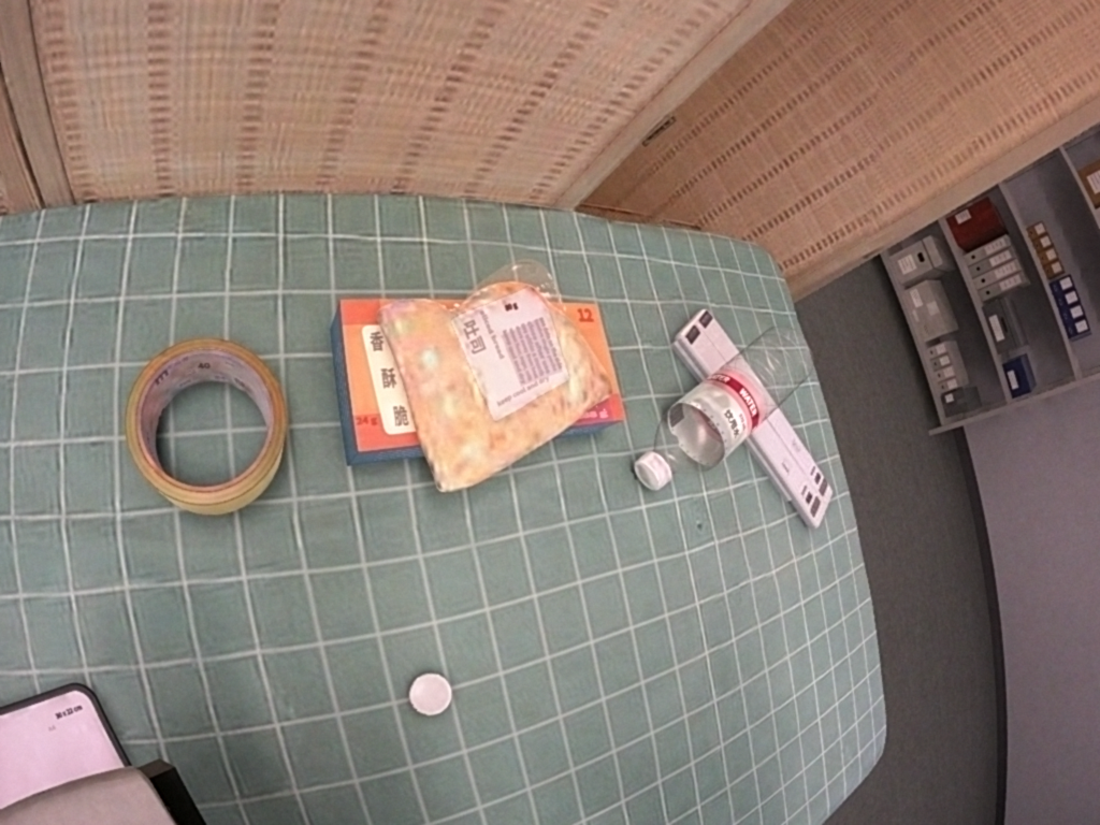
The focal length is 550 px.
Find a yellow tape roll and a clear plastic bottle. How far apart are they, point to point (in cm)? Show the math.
Yellow tape roll: pixel (144, 416), depth ≈ 24.5 cm
Clear plastic bottle: pixel (697, 418), depth ≈ 43.0 cm
Gap across the image ≈ 34.3 cm
Depth gap = 43.0 - 24.5 = 18.5 cm
Distance = √(gap across the image² + depth gap²) = √(34.3² + 18.5²) = 39.0 cm
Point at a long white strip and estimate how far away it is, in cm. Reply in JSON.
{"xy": [794, 466], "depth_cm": 54.5}
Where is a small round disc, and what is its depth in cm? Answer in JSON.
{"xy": [428, 688], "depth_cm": 31.5}
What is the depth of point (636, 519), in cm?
44.1
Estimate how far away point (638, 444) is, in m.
0.464
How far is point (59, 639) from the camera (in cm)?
21.1
